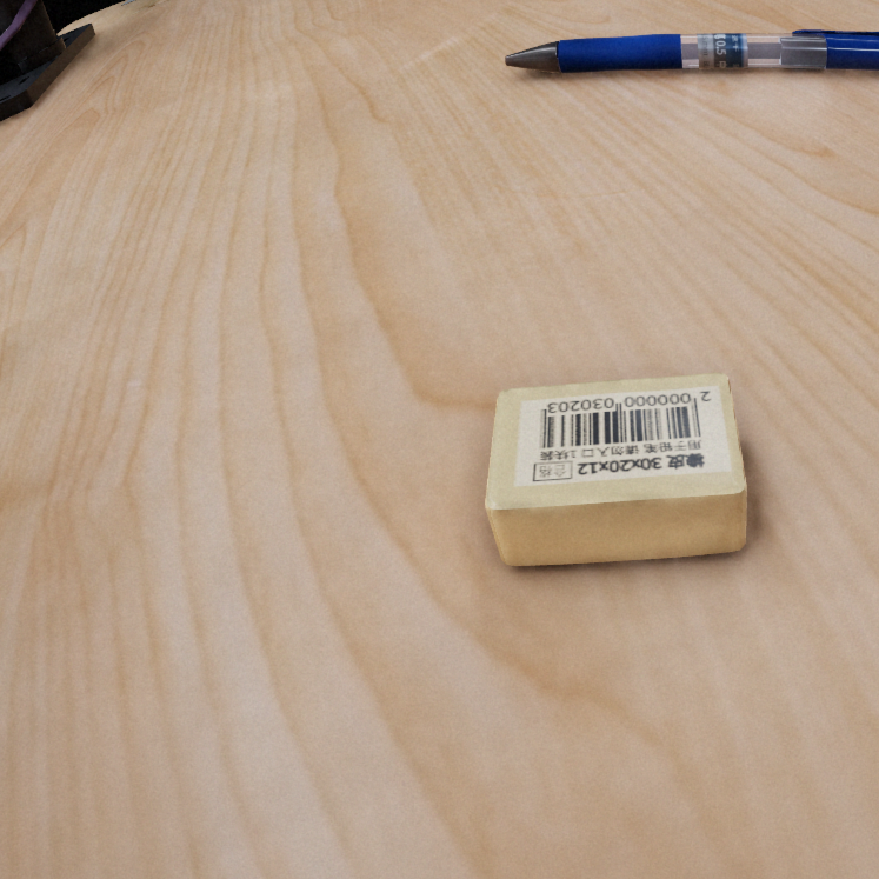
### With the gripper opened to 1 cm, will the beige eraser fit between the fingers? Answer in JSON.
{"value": false}

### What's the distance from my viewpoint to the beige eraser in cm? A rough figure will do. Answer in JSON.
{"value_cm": 8}

